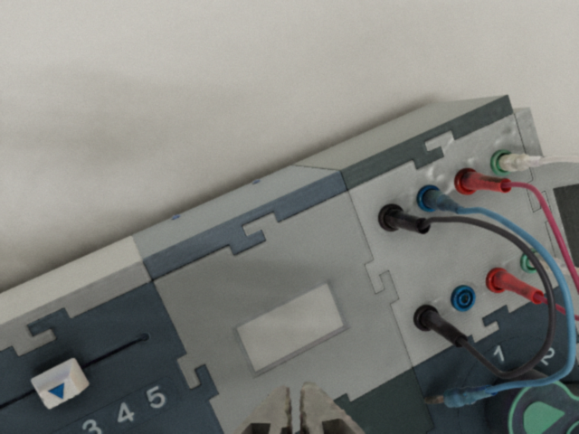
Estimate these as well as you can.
* **depth of the surface at (58,175):** 33.4 cm.
* **true distance the red wire plug at pixel (512,282) to the blue wire plug at pixel (439,202):** 6.0 cm.
* **lens-to-blue wire plug at pixel (439,202) distance:** 29.0 cm.
* **depth of the red wire plug at pixel (512,282):** 30.9 cm.
* **the surface at (169,205) vs the black wire plug at pixel (409,222) nearer:** The black wire plug at pixel (409,222).
* **the surface at (41,109) distance from lens:** 32.7 cm.
* **deeper of the surface at (564,0) and the surface at (369,353):** The surface at (564,0).
